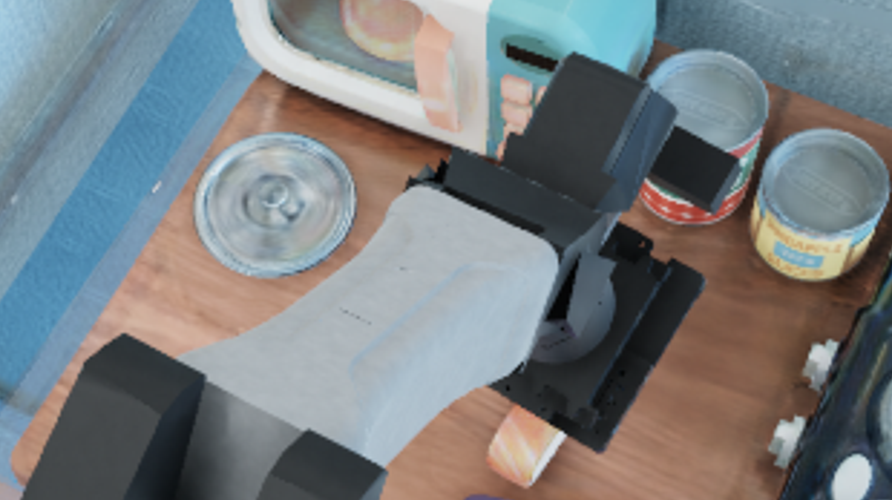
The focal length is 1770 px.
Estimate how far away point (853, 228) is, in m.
0.94
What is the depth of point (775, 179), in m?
0.97
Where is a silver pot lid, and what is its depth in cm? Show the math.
Pixel: (266, 193)
Endpoints: (192, 205), (356, 205)
Apparent size = 356 − 192 = 164 px
Real size ≈ 9.6 cm
Distance from the camera = focal length × real size / apparent size = 1770 × 9.6 / 164 = 103.6 cm
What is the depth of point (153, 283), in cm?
101.9
